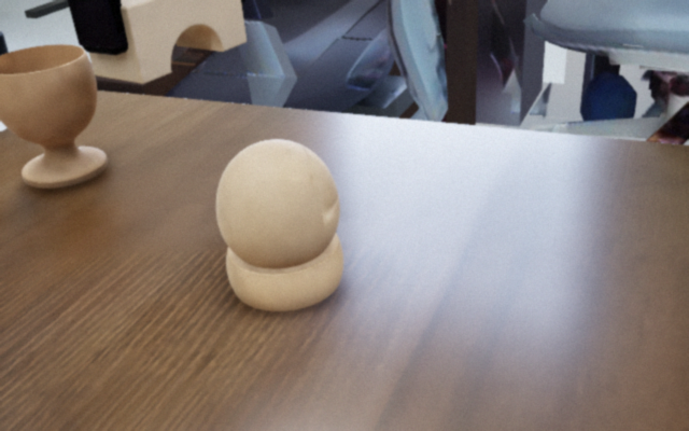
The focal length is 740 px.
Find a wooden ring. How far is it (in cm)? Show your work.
Position in the image: (248, 288)
Opposite edges: (230, 282), (343, 268)
Size in pixels = √((343 − 230)² + (282 − 268)²) = 114 px
Real size ≈ 4.0 cm
Depth = focal length × real size / size in pixels = 740 × 4.0 / 114 = 26.0 cm
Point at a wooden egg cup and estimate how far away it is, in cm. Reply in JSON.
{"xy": [51, 115], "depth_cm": 33.4}
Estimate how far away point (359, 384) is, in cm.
22.4
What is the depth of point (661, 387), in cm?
21.4
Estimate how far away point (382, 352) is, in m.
0.236
